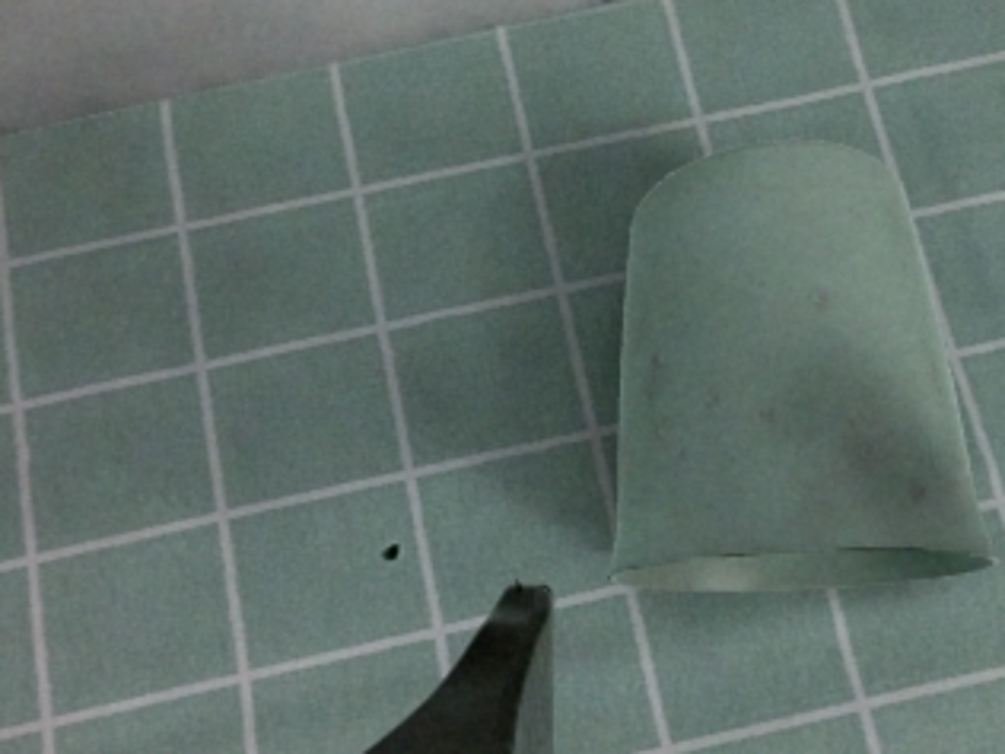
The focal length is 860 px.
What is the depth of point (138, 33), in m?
0.216
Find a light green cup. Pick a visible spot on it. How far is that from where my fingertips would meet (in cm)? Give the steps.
Where the fingertips would meet: at (903, 638), depth ~ 11.9 cm
Light green cup: at (726, 307), depth ~ 15.7 cm
Forward = object depth - fingertip depth = 15.7 - 11.9 = 3.8 cm
Right of the fingertips ~ -1.9 cm
Down from the fingertips ~ -5.1 cm
Total distance = sqrt(forward**2 + right**2 + down**2) = sqrt(3.8**2 + (-1.9)**2 + (-5.1)**2) = 6.6 cm
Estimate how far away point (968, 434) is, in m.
0.216
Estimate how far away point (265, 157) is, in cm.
23.3
